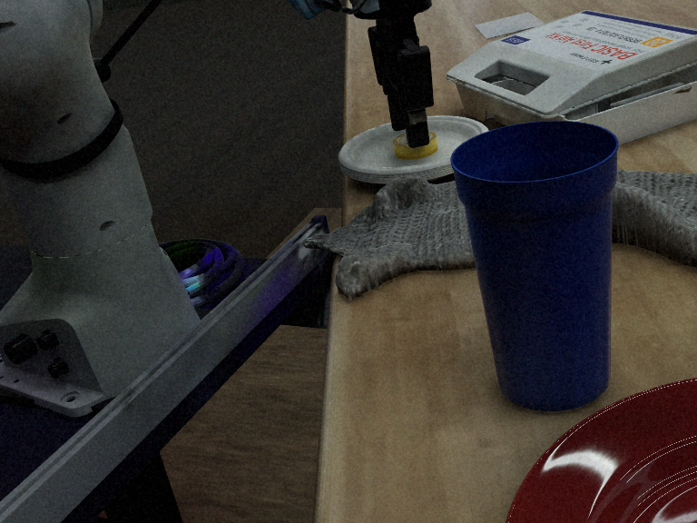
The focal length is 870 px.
I'd like the distance from the camera to the white paper at pixel 489,33. Use centimetres. No need to be exact. Approximately 132 centimeters.
Give me the depth of the blue cup at pixel 516,173. Use centimetres. No need to be exact. 50 centimeters, roughly.
Given 200 centimeters, is point 149,313 nearer the camera than that? Yes or no? yes
What is the depth value of point 369,74? Use centimetres. No need to be exact. 123 centimeters.
Point 421,508 and point 652,65: which of them is farther from the lens? The more distant is point 652,65.
distance camera point 613,156
Use centimetres. No need to be exact. 43 centimeters from the camera.
Kindly provide the distance between the white paper at pixel 489,33 and the blue cup at pixel 516,173. Use centimetres. No need to be exact. ~88 centimeters
